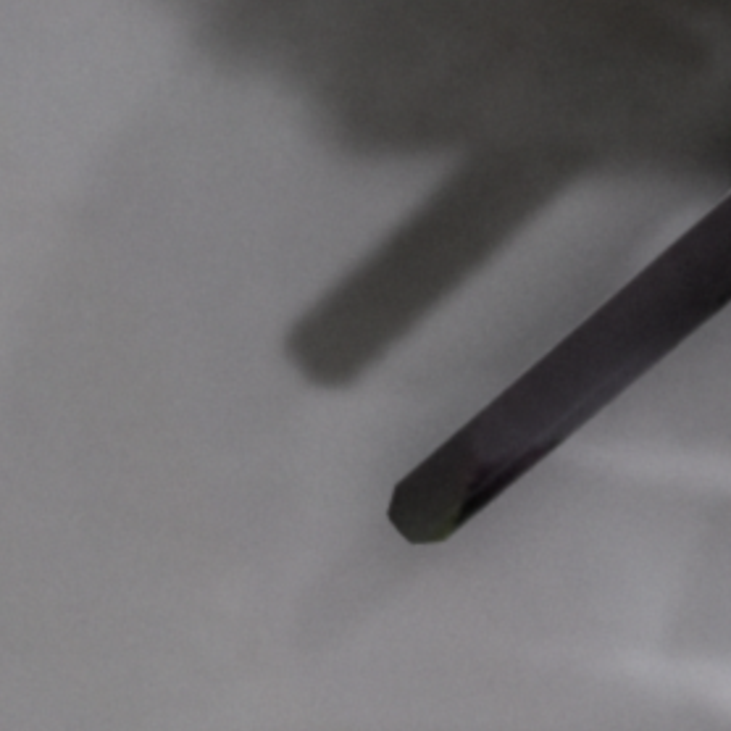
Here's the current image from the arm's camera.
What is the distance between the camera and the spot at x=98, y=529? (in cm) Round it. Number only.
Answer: 12
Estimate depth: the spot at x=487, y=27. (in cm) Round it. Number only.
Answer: 11
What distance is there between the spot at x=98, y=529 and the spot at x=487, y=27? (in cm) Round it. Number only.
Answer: 8
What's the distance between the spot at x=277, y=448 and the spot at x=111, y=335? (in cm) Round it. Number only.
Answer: 3
